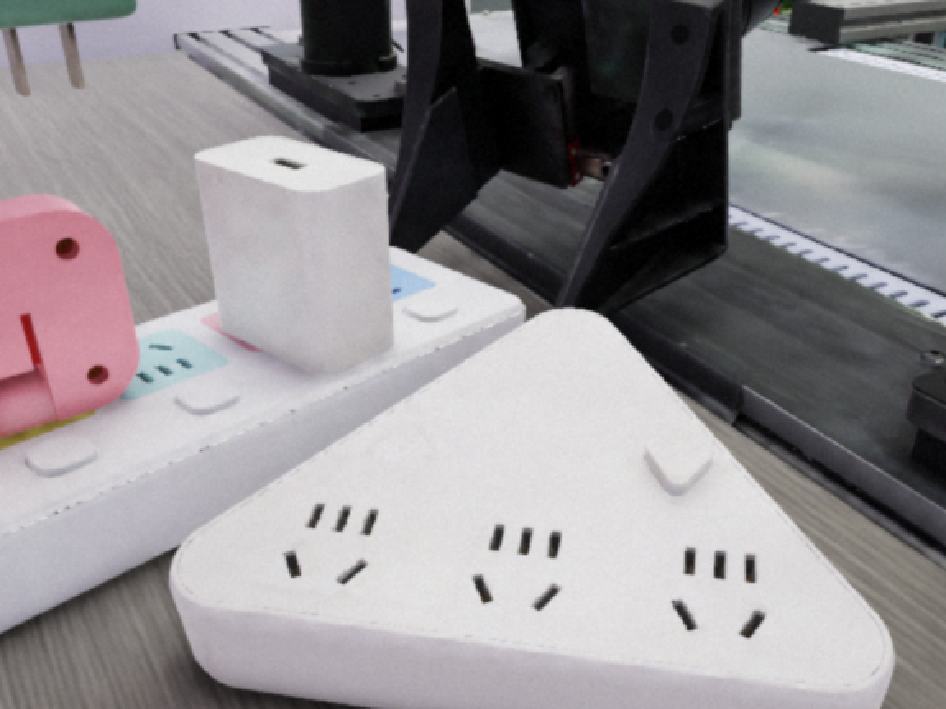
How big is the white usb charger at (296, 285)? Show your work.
Actual size ≈ 7.0 cm
Edge pixels: (288, 138), (301, 367)
Size in pixels = √((301 - 288)² + (367 - 138)²) = 229 px
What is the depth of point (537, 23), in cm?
39.2
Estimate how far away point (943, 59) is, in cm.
85.0
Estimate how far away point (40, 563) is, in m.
0.232
